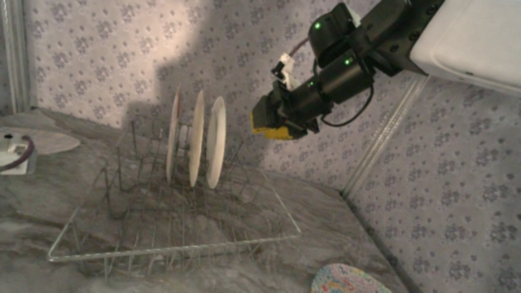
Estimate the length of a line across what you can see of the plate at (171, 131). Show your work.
Actual span ≈ 21.3 cm
Edge pixels: (167, 182), (178, 85)
Span in the image = √((178 − 167)² + (182 − 85)²) = 98 px
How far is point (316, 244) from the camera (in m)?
0.502
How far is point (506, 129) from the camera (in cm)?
45.2
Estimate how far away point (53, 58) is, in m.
0.578
